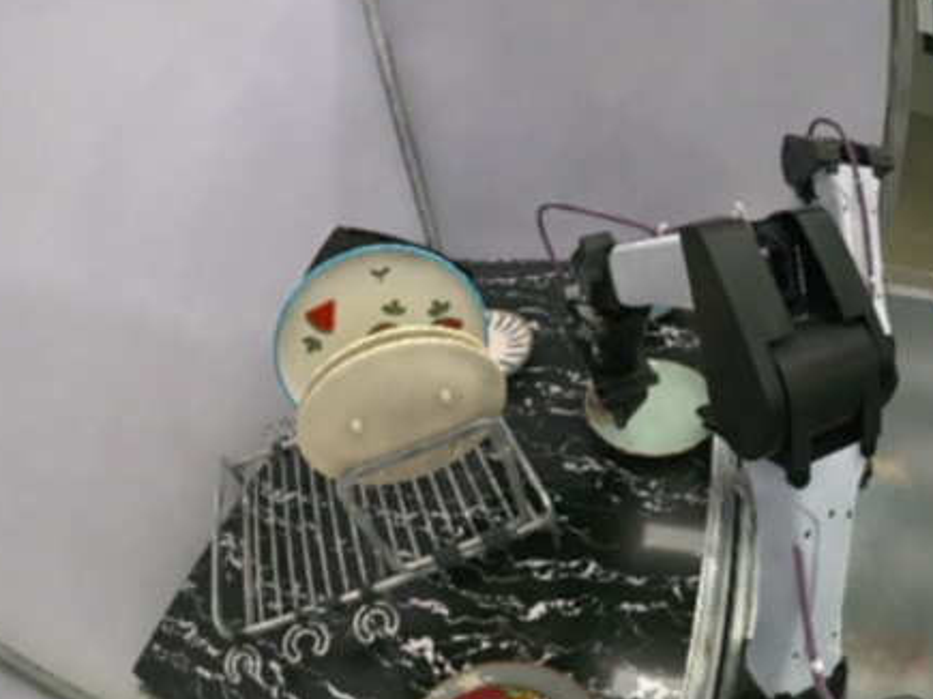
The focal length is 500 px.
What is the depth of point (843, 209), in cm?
38.6
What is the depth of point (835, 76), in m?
0.650
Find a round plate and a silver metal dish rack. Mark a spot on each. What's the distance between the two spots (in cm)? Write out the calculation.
Round plate: pixel (342, 414), depth ≈ 35.0 cm
Silver metal dish rack: pixel (440, 562), depth ≈ 50.5 cm
Difference in the image plane ≈ 17.0 cm
Depth difference = 50.5 - 35.0 = 15.5 cm
Distance = sqrt(difference in the image plane^2 + depth difference^2) = sqrt(17.0^2 + 15.5^2) = 23.0 cm
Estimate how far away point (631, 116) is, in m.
0.863
